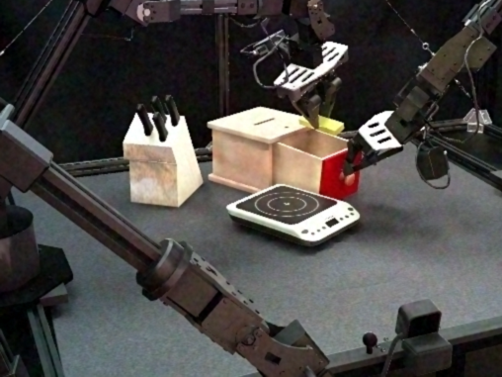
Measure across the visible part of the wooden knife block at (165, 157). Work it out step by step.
True span ≈ 11.5 cm
Endpoints: (129, 164), (194, 153)
Span in pixels = √((194 − 129)² + (164 − 153)²) = 66 px
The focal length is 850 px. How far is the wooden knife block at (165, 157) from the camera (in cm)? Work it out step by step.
Depth = focal length × true span ÷ span in pixels = 850 × 11.5 ÷ 66 = 148.1 cm
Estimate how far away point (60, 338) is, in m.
1.02
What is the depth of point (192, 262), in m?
0.61
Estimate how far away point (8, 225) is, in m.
1.08
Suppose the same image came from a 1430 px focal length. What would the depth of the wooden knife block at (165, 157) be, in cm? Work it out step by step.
Depth = focal length × true span ÷ span in pixels = 1430 × 11.5 ÷ 66 = 249.2 cm
